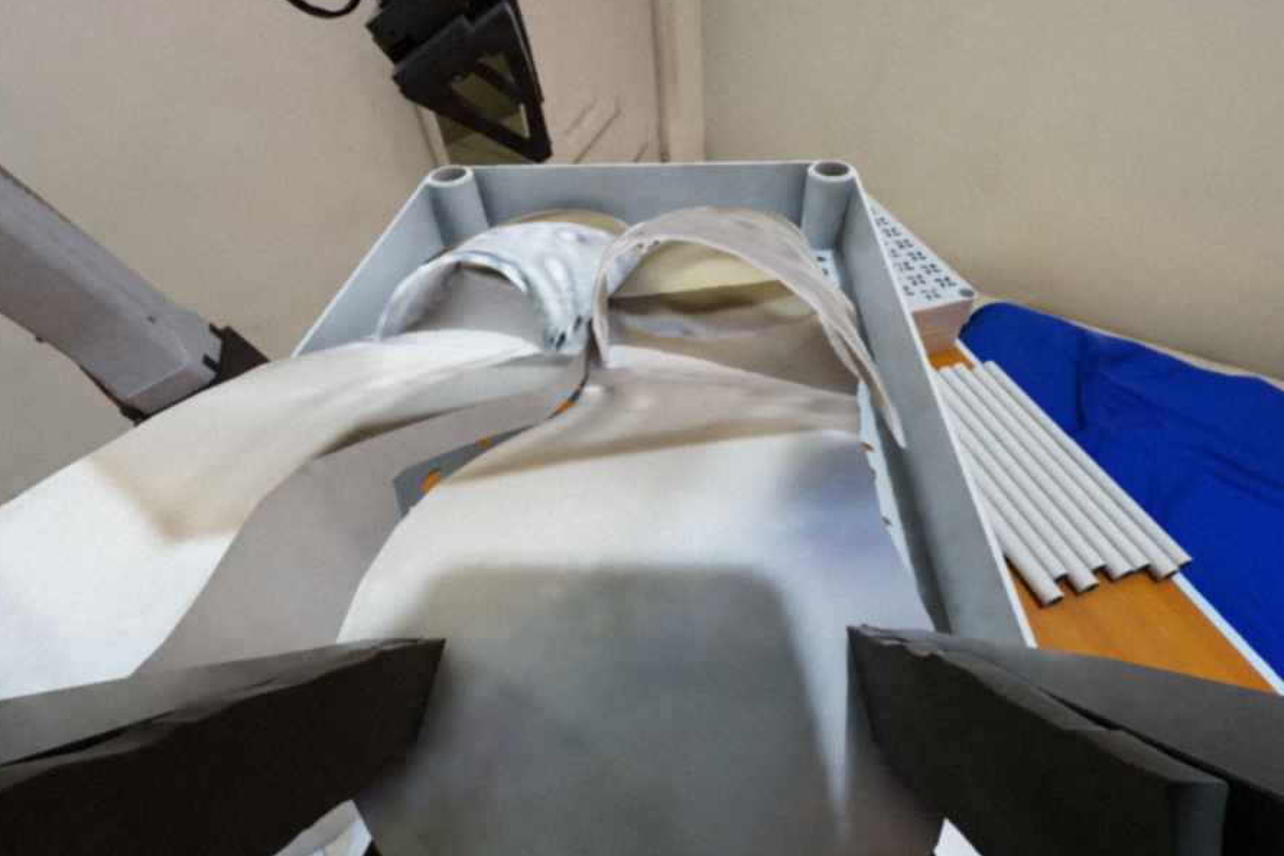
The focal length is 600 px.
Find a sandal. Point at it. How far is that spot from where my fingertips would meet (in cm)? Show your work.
Where the fingertips would meet: pixel (657, 655), depth ≈ 8.7 cm
Sandal: pixel (610, 745), depth ≈ 5.5 cm
Ahead = object depth - fingertip depth = 5.5 - 8.7 = -3.2 cm
Right of the fingertips ≈ -0.3 cm
Down from the fingertips ≈ -0.5 cm
Total distance = √(ahead² + right² + down²) = √((-3.2)² + (-0.3)² + (-0.5)²) = 3.3 cm
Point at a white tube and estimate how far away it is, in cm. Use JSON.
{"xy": [978, 432], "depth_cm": 56.8}
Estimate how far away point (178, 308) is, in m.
0.400
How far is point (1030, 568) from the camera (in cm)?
46.7
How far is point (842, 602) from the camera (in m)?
0.066
